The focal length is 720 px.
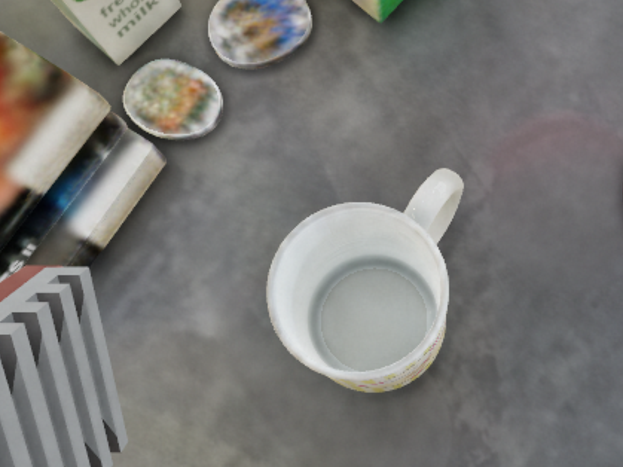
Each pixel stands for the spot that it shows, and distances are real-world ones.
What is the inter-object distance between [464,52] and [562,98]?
0.214 ft

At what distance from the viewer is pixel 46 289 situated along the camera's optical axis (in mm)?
70

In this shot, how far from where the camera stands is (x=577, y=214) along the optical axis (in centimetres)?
40.1

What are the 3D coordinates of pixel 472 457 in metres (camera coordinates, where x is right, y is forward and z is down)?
(0.087, 0.375, 0.121)

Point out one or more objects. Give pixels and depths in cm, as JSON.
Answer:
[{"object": "blue mottled disc", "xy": [259, 11], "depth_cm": 45.9}, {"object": "small mottled disc", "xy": [185, 110], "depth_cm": 44.9}, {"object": "mug", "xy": [384, 272], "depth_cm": 40.4}]

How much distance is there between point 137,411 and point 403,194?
18.9 centimetres

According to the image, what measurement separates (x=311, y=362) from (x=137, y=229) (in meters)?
0.172

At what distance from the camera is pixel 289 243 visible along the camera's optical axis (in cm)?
32.4

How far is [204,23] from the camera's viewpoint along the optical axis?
469 millimetres

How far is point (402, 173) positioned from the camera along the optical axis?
1.392 ft

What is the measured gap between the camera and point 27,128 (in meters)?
0.411

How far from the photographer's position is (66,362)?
0.071m

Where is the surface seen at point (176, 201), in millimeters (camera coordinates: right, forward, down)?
(-73, 441, -16)

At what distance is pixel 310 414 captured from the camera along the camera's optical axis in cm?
39.6
